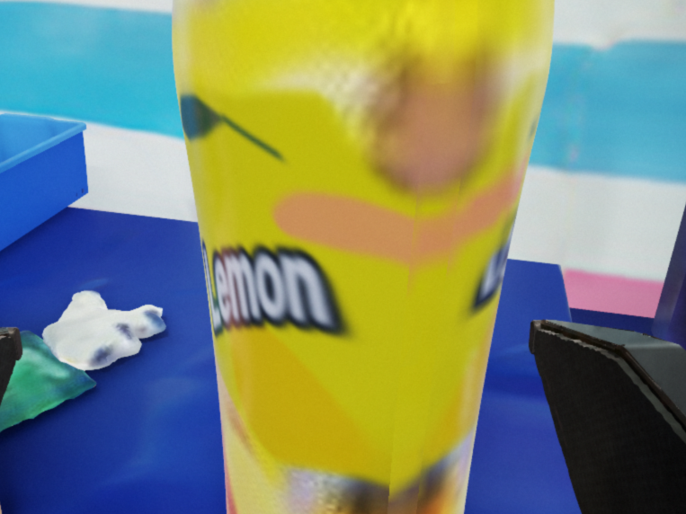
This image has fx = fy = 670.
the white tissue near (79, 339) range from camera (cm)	27.3
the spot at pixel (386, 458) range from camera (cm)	12.8
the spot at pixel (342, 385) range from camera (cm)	11.9
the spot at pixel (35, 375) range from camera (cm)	26.4
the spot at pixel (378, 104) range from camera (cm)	9.2
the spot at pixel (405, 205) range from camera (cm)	10.1
